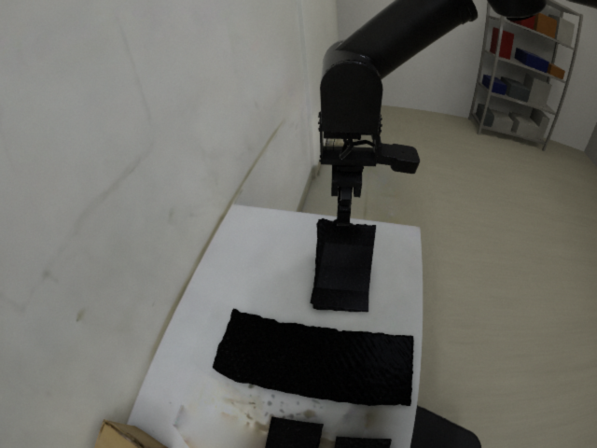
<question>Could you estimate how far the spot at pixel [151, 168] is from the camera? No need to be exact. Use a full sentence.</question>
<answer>By my estimate, the spot at pixel [151, 168] is 20 inches from the camera.</answer>
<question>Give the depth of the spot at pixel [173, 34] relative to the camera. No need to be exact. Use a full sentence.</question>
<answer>The depth of the spot at pixel [173, 34] is 18 inches.</answer>
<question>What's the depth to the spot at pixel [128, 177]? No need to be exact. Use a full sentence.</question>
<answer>The spot at pixel [128, 177] is at a depth of 17 inches.</answer>
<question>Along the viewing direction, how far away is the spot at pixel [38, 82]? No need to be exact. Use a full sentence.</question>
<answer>The depth at the spot at pixel [38, 82] is 8 inches.</answer>
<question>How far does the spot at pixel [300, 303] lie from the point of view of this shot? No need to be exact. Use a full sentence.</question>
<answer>From where the picture was taken, the spot at pixel [300, 303] is about 24 inches away.</answer>
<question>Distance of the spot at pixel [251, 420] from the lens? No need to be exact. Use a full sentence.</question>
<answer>In this image, the depth of the spot at pixel [251, 420] is roughly 17 inches.</answer>
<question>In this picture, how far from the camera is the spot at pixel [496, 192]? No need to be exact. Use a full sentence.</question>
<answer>The photo places the spot at pixel [496, 192] at a depth of 71 inches.</answer>
